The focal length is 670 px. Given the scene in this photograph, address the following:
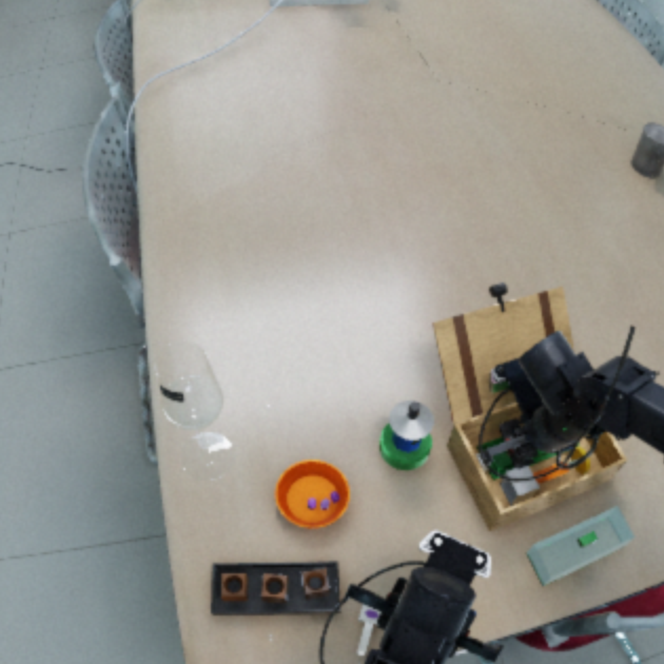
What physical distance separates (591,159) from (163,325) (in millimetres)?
934

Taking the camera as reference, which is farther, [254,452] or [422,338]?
[422,338]

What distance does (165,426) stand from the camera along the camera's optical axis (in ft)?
3.002

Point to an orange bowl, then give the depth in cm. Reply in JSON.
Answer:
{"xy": [302, 477], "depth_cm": 86.9}

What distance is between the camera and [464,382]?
85.7 centimetres

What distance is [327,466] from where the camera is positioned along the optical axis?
86.3cm

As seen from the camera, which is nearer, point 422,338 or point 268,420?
point 268,420

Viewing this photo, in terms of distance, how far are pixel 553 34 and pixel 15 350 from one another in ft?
5.940

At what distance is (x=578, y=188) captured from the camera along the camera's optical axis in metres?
1.258

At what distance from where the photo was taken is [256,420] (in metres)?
0.926

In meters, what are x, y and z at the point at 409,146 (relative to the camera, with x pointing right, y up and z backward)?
(0.155, 0.374, -1.312)

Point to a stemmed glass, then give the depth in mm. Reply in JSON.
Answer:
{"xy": [197, 405], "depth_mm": 725}

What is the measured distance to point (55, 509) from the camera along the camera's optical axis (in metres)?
1.593

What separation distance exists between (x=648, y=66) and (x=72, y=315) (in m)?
1.835

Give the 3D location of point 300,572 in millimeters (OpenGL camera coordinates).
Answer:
(-40, -295, -790)

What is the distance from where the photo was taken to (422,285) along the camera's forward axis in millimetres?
1085

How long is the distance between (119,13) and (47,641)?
163.3 cm

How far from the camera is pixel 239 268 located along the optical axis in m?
1.097

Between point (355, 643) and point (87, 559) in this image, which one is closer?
point (355, 643)
